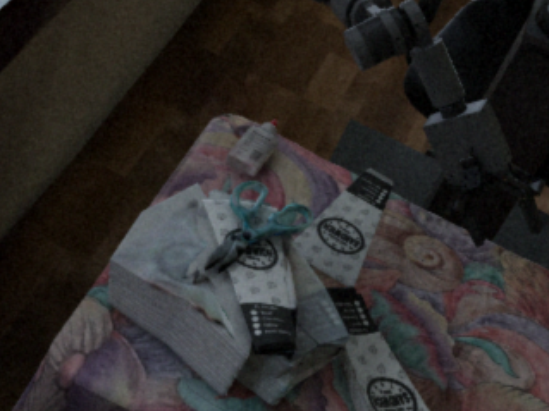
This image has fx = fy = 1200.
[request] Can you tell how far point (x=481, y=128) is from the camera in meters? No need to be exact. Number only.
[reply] 1.6
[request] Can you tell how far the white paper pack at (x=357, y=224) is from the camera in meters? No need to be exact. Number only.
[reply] 1.9
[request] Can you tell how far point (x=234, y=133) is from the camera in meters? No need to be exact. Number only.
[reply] 2.0
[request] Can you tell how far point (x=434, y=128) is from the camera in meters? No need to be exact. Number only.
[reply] 1.7
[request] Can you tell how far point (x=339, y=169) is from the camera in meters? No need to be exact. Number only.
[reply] 2.0
